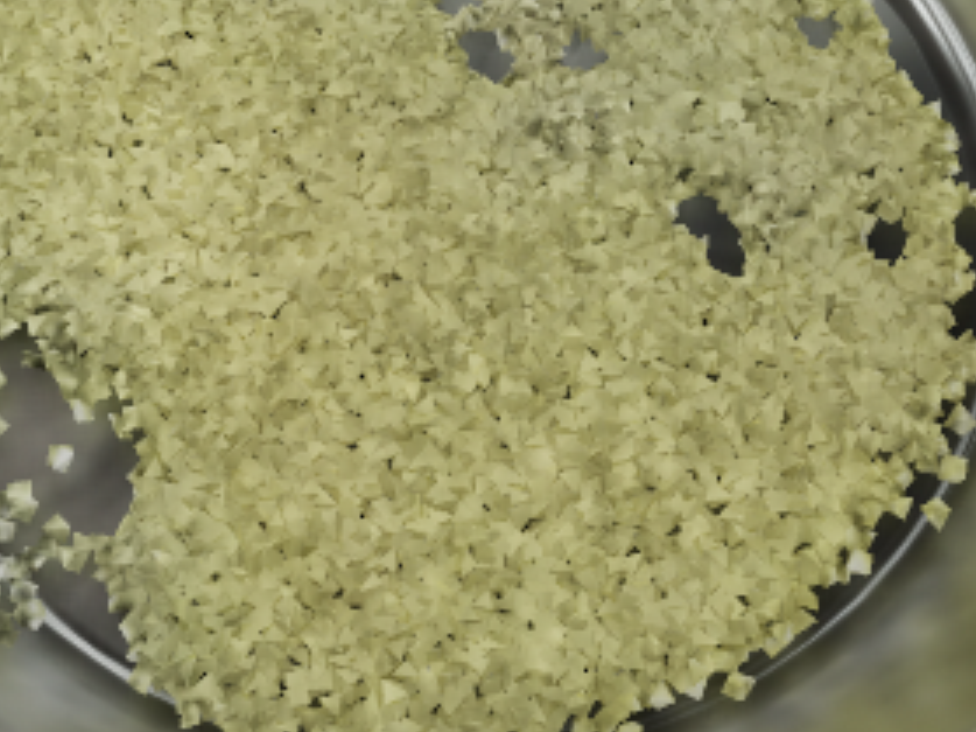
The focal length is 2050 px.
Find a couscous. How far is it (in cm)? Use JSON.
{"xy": [792, 285], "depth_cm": 15.8}
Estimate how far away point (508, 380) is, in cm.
15.5
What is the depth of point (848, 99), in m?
0.165
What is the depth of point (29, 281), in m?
0.160
